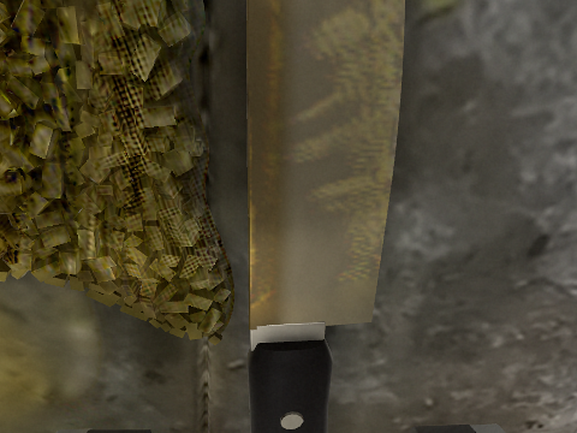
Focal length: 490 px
Measured from the camera, the kitchen knife located at (348, 148) is 0.07 m away.
The vector from the kitchen knife located at (348, 148) to point (263, 361) has a length of 0.04 m.
Measured point to point, point (305, 161) and point (30, 57) are 0.04 m apart.
The z-distance from the camera to point (340, 53) is 0.06 m.
Point (340, 53) and point (238, 219) are 0.03 m apart.
In camera coordinates, point (238, 219) has a depth of 0.08 m.
The estimated depth of point (131, 136) from the camera is 0.07 m.
